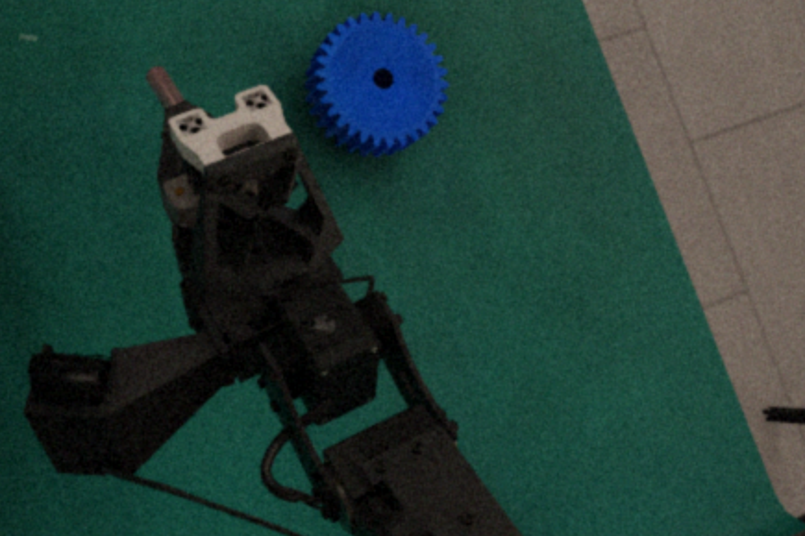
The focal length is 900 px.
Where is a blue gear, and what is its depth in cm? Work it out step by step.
Location: (371, 67)
Edges: (322, 40), (428, 129)
Size in the image = √((428 − 322)² + (129 − 40)²) = 138 px
True size ≈ 9.7 cm
Distance = focal length × true size / size in the image = 900 × 9.7 / 138 = 63.3 cm
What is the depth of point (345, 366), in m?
0.346
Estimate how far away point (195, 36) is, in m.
0.644
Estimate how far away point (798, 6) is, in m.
1.704
